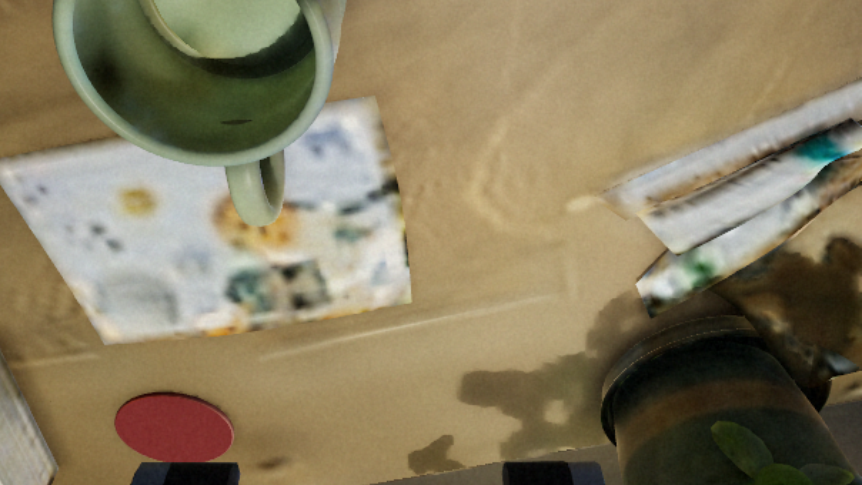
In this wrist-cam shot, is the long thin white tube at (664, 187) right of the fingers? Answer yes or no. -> yes
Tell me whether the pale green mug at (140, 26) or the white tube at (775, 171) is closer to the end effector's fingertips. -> the pale green mug
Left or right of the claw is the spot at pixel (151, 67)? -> left
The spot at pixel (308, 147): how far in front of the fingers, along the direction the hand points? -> 9.7 inches
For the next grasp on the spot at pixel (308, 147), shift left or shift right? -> left
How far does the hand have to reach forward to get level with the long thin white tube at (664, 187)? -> 9.6 inches
